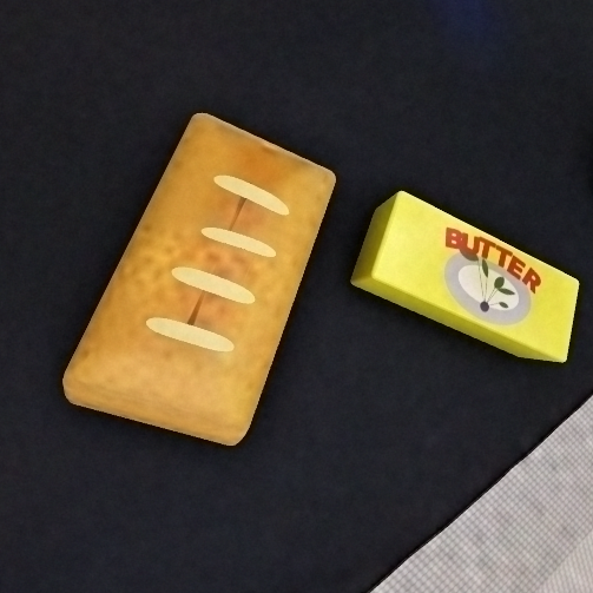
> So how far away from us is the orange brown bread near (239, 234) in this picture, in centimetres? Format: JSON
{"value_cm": 8.7}
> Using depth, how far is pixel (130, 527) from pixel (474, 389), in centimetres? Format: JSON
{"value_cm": 13.0}
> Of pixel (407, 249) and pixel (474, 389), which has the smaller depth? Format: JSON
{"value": "pixel (407, 249)"}
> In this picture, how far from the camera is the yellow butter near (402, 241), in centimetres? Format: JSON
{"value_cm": 10.8}
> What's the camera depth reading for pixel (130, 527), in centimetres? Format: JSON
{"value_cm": 10.8}
